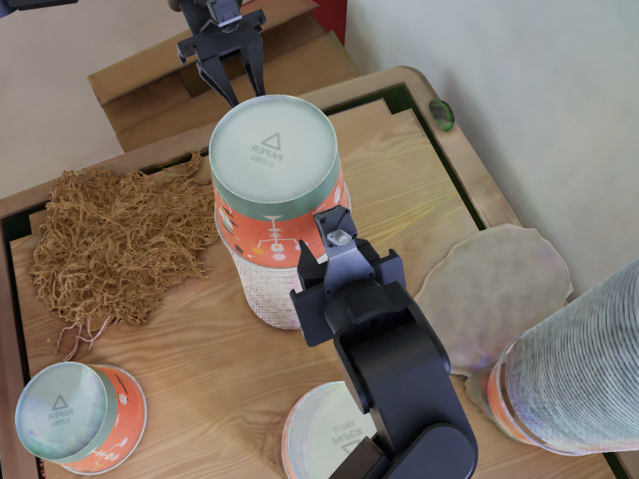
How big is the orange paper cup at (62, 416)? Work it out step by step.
Physical size ≈ 19.4 cm
Edge pixels: (15, 413), (145, 423)
Size in the image = √((145 − 15)² + (423 − 413)²) = 130 px
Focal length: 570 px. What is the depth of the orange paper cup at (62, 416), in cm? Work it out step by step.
Depth = focal length × physical size ÷ size in the image = 570 × 19.4 ÷ 130 = 85.1 cm
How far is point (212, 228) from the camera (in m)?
1.02
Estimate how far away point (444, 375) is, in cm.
41.2
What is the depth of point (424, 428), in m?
0.40
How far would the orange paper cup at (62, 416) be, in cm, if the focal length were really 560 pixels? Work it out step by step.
Depth = focal length × physical size ÷ size in the image = 560 × 19.4 ÷ 130 = 83.6 cm
